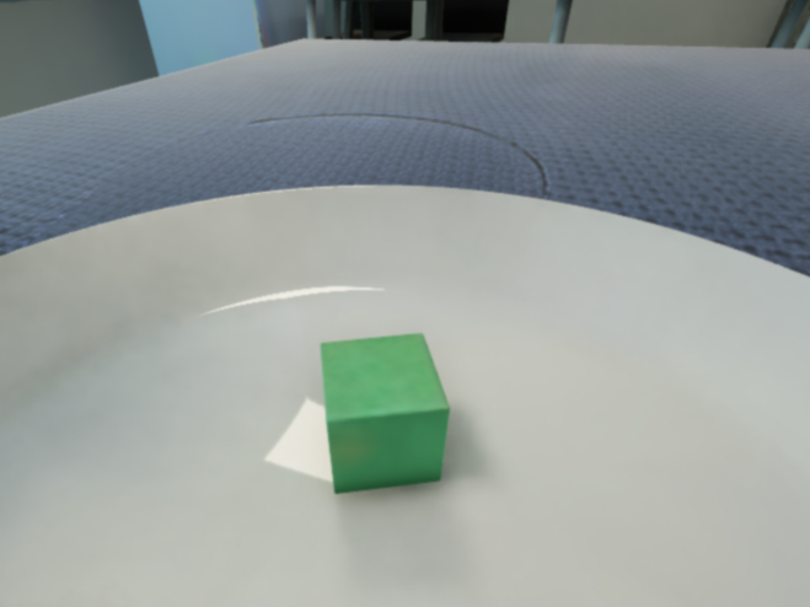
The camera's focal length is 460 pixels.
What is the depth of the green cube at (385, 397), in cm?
8.5
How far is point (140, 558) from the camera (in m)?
0.077
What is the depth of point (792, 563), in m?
0.075
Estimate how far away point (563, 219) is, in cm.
14.1
